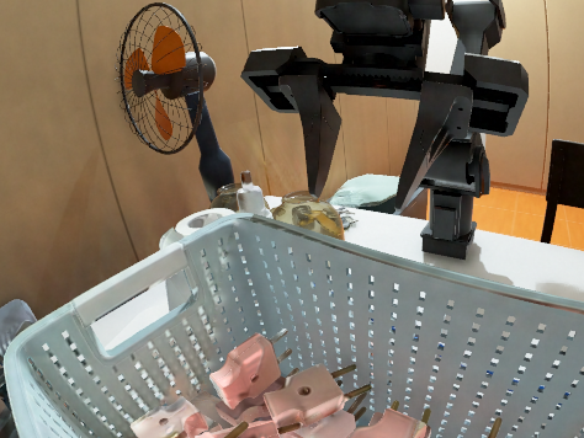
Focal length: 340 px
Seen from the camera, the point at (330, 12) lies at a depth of 16 centimetres.
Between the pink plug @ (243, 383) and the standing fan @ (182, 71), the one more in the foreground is the pink plug.
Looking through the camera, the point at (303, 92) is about 21 centimetres away.
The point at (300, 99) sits 21 centimetres from the camera.
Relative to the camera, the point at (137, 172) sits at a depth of 96 centimetres.
